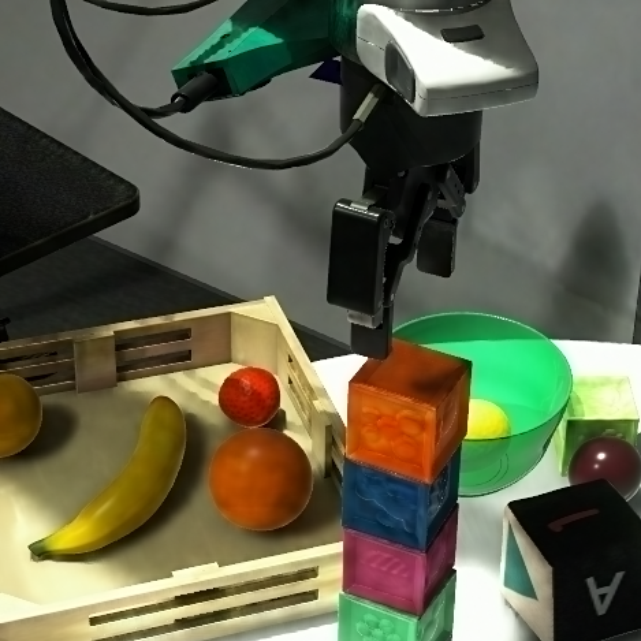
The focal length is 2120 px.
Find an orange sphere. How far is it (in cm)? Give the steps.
Pixel: (248, 469)
Edge pixels: (209, 479), (312, 479)
Size in pixels = 312 - 209 = 103 px
Actual size ≈ 7.1 cm
Depth = focal length · actual size / size in pixels = 2120 · 7.1 / 103 = 146.1 cm
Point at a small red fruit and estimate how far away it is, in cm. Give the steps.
Pixel: (252, 391)
Edge pixels: (218, 397), (280, 397)
Size in pixels = 280 - 218 = 62 px
Actual size ≈ 4.5 cm
Depth = focal length · actual size / size in pixels = 2120 · 4.5 / 62 = 153.9 cm
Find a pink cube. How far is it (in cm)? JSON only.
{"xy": [387, 567], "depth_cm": 126.4}
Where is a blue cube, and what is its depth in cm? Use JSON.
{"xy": [401, 507], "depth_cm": 123.1}
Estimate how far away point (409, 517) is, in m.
1.233
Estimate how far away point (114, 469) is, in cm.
152.8
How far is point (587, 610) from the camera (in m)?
1.393
